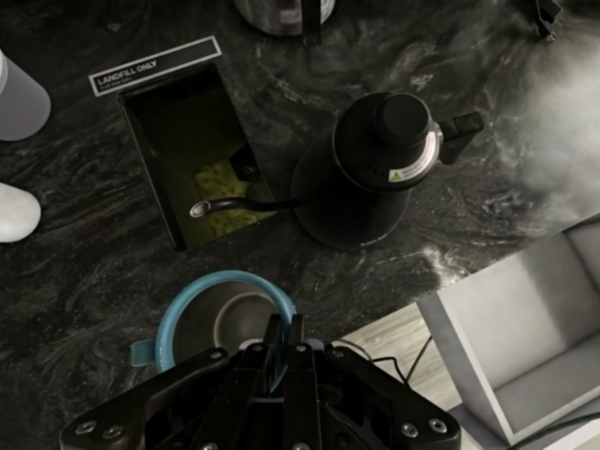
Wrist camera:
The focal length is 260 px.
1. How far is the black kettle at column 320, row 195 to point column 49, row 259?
about 34.9 centimeters
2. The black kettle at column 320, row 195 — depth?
about 25.6 centimeters
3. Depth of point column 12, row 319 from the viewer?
about 32.9 centimeters
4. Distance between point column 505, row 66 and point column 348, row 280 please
about 41.1 centimeters
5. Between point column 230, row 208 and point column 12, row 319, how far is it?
about 33.3 centimeters
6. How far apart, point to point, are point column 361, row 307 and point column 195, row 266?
about 21.9 centimeters
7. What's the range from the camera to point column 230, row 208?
about 21.6 centimeters
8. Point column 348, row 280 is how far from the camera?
about 33.8 centimeters
